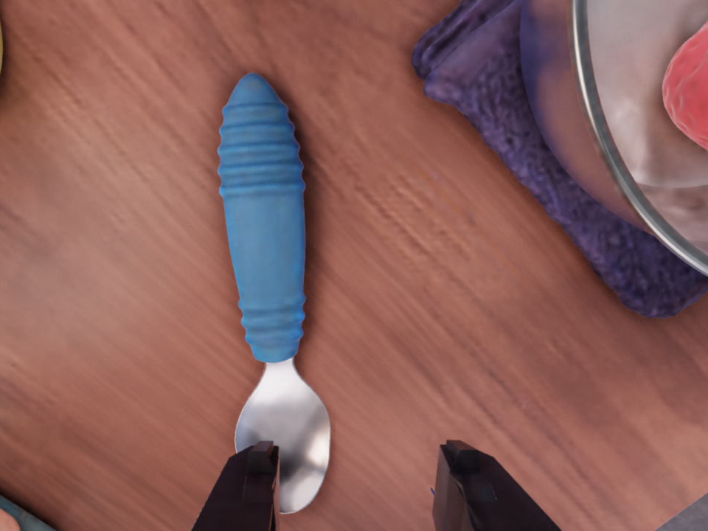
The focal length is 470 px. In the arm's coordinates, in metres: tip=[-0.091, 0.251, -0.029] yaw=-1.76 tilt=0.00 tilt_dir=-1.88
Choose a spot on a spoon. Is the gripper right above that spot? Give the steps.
Spoon: at (260, 271)
Spot straight below the gripper: (345, 397)
Error right in the image ≈ -0.025 m
Error up in the image ≈ 0.048 m
Image right, in the arm's axes = (cos(yaw), sin(yaw)) = (cos(-1.76), sin(-1.76)) = (-0.188, -0.982)
Image up, in the arm's axes = (-sin(yaw), cos(yaw)) = (0.982, -0.188)
Move = error right * image right + error up * image up = -0.025 * (-0.188, -0.982) + 0.048 * (0.982, -0.188) = (0.052, 0.016) m
Target = tip + move = (-0.091, 0.251) + (0.052, 0.016) = (-0.039, 0.267) m
Length of the move = sqrt(0.052^2 + 0.016^2) = 0.054 m
Lined up (within 0.02 m)? 0.054 >= 0.02, so no
